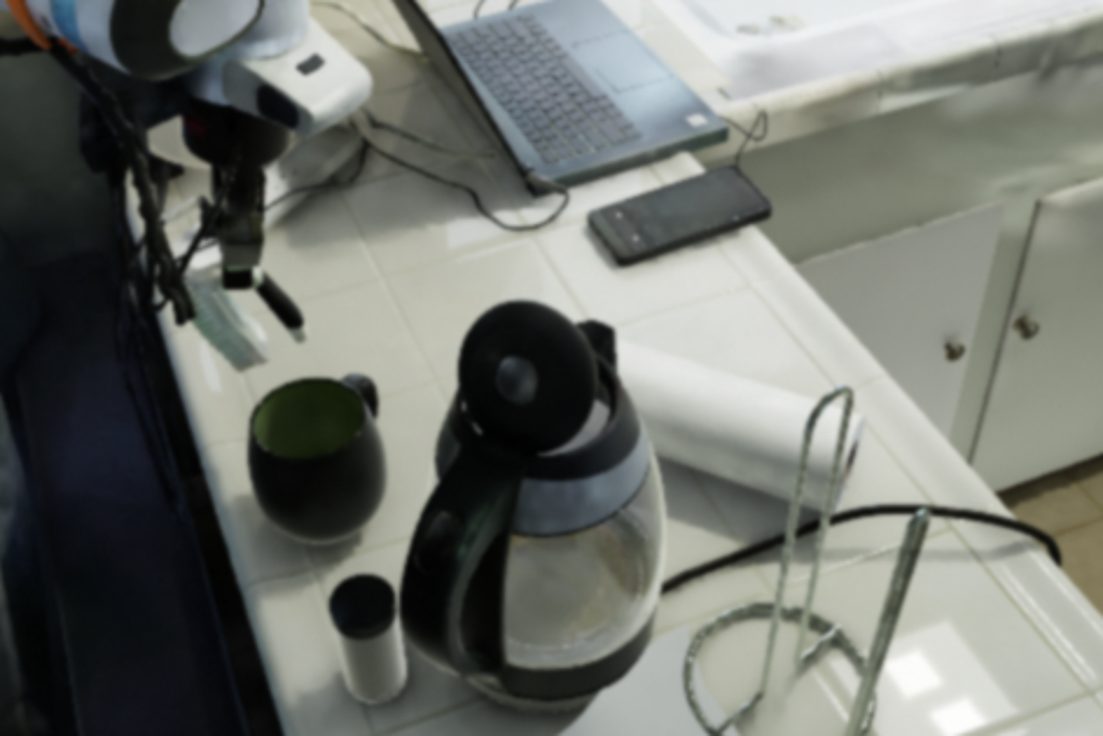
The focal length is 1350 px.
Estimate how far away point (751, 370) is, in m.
1.16
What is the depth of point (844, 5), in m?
1.86
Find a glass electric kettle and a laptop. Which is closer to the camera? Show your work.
Glass electric kettle: pixel (555, 552), depth ≈ 81.0 cm
Laptop: pixel (545, 92), depth ≈ 146.3 cm
Compare the depths: 81.0 < 146.3
Closer: glass electric kettle
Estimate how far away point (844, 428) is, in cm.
77.2
